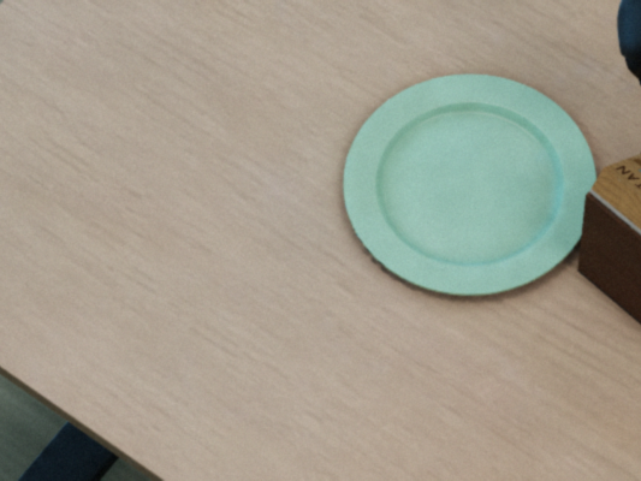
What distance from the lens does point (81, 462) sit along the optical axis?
104.84 inches

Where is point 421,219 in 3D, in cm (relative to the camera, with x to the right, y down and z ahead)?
(9.9, -2.1, 205.9)

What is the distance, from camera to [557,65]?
2.140 metres

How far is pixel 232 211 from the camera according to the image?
2083mm

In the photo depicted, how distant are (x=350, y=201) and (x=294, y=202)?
0.060m

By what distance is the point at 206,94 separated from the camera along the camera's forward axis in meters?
2.149

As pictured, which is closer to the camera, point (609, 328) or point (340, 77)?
point (609, 328)

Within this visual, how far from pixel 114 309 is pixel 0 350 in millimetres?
116

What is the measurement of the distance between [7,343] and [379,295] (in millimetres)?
362

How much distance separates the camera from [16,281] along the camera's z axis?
206.1 cm

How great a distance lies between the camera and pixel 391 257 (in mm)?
2031

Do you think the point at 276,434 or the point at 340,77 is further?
the point at 340,77

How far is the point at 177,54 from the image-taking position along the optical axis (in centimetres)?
217.4

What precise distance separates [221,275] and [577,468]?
394 mm

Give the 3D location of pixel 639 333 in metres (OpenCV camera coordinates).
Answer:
(0.303, 0.089, 1.994)

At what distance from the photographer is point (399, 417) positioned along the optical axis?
1969 millimetres

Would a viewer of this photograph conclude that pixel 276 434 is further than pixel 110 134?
No
